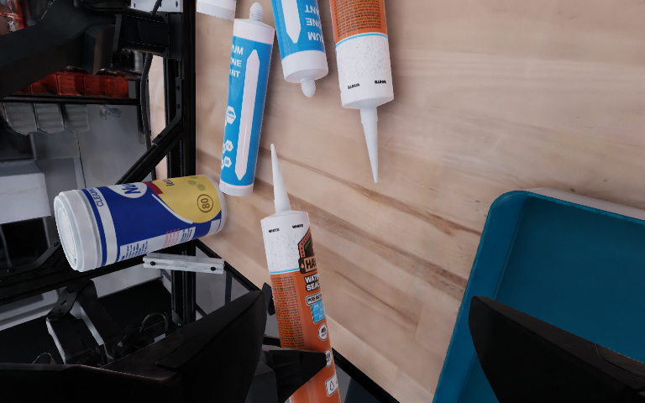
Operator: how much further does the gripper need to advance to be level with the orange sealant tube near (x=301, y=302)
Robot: Around 17.4 centimeters
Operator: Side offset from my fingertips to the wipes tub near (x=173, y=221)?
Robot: 25.2 centimeters left
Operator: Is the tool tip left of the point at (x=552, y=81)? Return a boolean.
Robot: True
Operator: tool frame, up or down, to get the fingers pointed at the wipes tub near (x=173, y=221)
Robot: Down
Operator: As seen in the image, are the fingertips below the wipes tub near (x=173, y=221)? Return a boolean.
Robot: True
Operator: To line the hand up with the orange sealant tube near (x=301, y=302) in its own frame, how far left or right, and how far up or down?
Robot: 4.2 centimeters left, 10.0 centimeters down
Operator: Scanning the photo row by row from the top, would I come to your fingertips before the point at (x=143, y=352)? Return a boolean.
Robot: True
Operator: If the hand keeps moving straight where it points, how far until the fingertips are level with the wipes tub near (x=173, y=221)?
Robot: Around 35.8 centimeters
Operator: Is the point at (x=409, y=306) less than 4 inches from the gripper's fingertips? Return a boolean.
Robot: False
